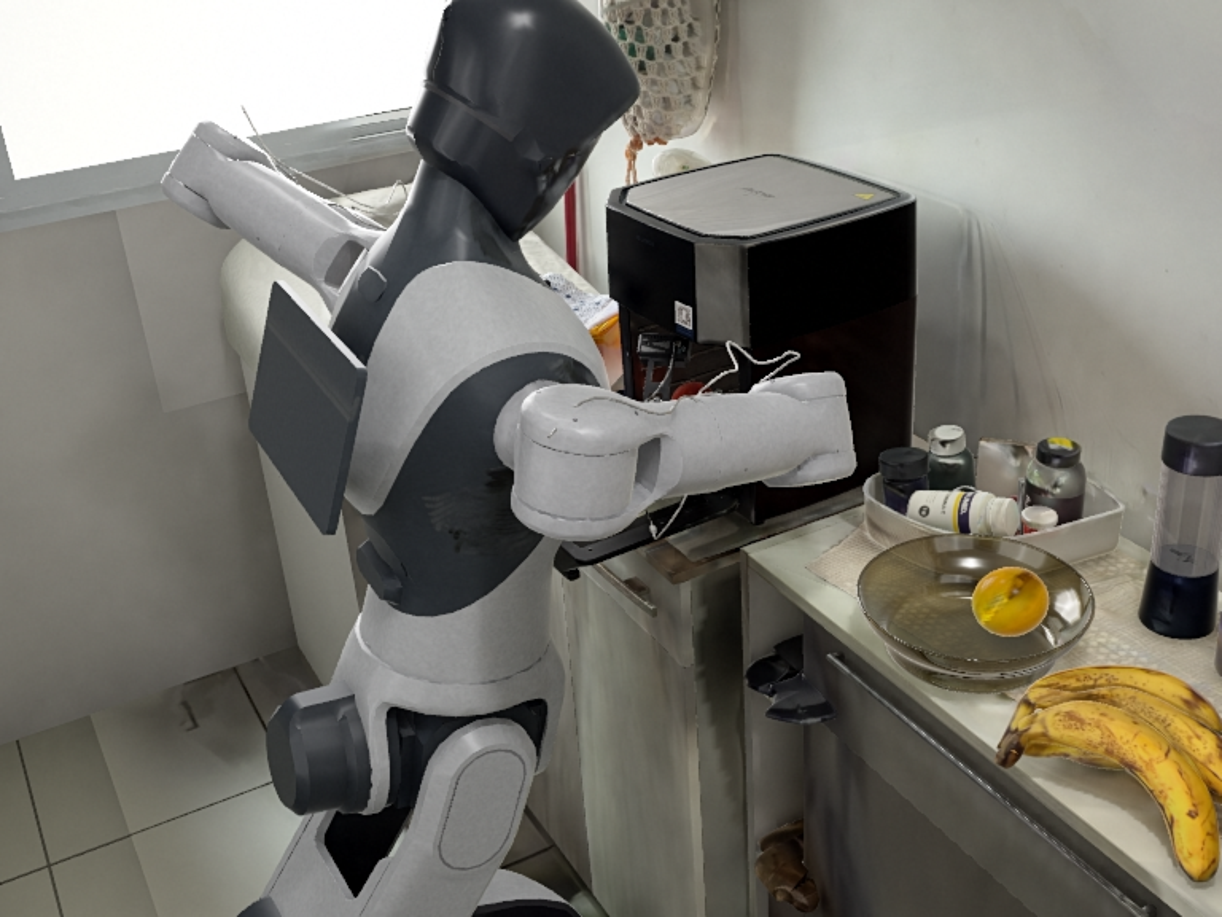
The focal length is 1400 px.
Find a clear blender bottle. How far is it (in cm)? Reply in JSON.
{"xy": [1176, 605], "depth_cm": 150.8}
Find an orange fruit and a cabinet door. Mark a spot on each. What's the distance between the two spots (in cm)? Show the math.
Orange fruit: at (1017, 594), depth ~ 149.9 cm
Cabinet door: at (640, 839), depth ~ 215.1 cm
Offset in the image plane ~ 58.8 cm
Depth offset = 215.1 - 149.9 = 65.2 cm
Distance = sqrt(offset in the image plane**2 + depth offset**2) = sqrt(58.8**2 + 65.2**2) = 87.8 cm
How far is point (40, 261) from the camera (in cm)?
266.1
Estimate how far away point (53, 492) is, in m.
2.84
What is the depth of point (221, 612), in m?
3.13
